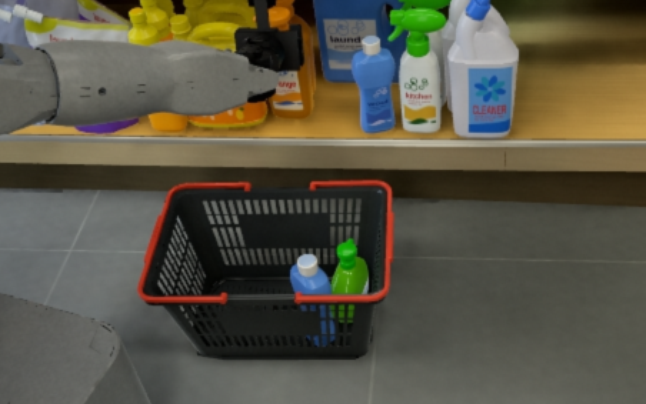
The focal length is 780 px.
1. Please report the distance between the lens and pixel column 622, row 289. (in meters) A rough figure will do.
1.3
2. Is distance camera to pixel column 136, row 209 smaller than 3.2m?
Yes
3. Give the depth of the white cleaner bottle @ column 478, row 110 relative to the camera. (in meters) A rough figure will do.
1.3
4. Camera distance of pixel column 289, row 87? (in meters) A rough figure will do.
1.4
